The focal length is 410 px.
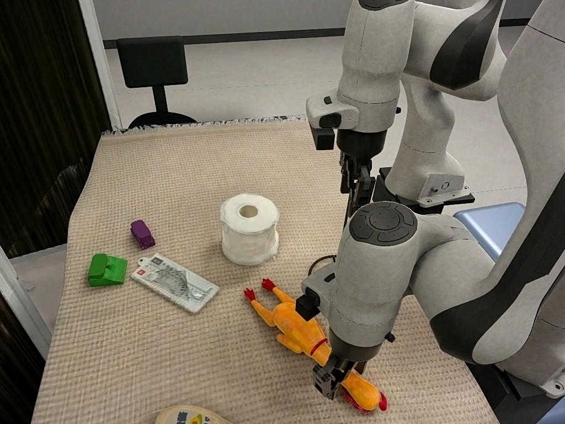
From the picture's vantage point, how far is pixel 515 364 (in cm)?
70.1

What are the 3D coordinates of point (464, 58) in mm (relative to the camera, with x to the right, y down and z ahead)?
(235, -198, 529)

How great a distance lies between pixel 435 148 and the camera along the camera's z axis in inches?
38.81

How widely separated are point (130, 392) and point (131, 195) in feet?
1.767

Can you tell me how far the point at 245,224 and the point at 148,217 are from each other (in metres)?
0.297

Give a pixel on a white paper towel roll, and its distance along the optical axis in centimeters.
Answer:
(261, 237), 85.8 centimeters

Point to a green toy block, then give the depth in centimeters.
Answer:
(106, 267), 84.9 centimeters

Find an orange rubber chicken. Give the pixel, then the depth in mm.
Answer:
[294, 323], 722 mm

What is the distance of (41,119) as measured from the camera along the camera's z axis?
145.4cm

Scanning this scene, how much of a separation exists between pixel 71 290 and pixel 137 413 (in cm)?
31.0

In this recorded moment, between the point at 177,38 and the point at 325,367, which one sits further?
the point at 177,38

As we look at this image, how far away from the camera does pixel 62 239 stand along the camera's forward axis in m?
1.779

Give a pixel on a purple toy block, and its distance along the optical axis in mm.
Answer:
(144, 240), 911 mm

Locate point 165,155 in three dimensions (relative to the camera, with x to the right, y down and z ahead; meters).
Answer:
(-0.346, -0.167, 1.214)

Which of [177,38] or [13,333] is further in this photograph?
[177,38]

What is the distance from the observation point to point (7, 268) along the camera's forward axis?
112.3cm

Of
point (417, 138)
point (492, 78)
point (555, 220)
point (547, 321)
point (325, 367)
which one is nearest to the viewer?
point (555, 220)

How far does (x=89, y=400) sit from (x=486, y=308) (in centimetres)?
61.6

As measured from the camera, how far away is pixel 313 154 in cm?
124.0

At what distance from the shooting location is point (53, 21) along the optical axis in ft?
4.260

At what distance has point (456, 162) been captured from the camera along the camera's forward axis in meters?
1.071

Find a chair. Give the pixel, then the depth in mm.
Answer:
[138,62], 1666 mm
